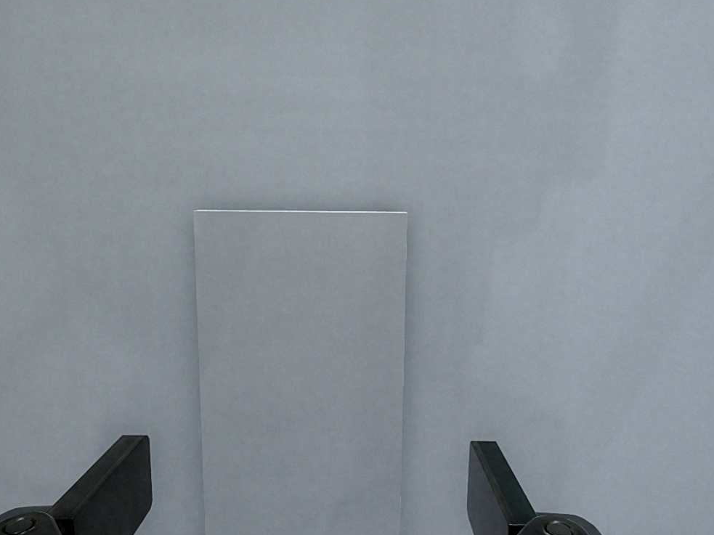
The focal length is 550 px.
sensor-to-pixel (553, 318) distance: 172mm
pixel (592, 154) range from camera: 164mm
depth of pixel (431, 189): 166mm
direct distance pixel (149, 129)–pixel (586, 325): 148mm
pixel (149, 129) camera depth: 164mm
pixel (504, 282) camera range: 170mm
pixel (586, 325) range from camera: 172mm
pixel (544, 252) camera distance: 169mm
